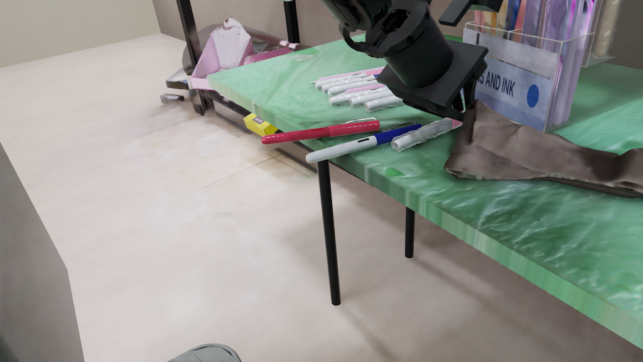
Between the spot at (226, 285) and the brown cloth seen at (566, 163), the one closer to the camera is the brown cloth seen at (566, 163).
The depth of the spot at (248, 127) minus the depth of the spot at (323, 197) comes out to 68.8 cm.
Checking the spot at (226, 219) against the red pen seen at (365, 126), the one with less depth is the red pen seen at (365, 126).
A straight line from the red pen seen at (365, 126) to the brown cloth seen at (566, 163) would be 20.9 cm long.
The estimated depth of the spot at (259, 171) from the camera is 147.1 cm.
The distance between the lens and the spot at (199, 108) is 204.7 cm.
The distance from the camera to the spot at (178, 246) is 116.1 cm.
